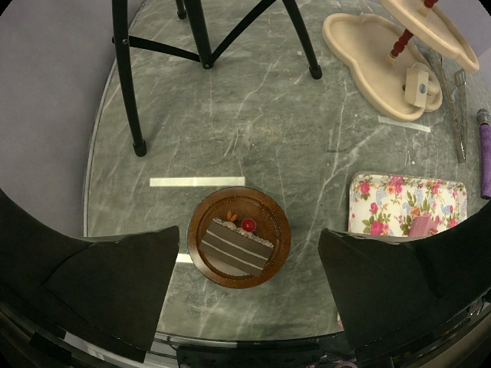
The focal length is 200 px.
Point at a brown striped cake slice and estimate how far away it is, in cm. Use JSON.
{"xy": [229, 239], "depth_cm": 18.7}
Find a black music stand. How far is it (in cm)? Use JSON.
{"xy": [119, 38], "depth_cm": 11.4}
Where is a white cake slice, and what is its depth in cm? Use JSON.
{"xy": [412, 90], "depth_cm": 23.5}
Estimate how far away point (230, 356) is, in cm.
20.3
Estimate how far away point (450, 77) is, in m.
0.284
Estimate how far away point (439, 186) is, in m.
0.241
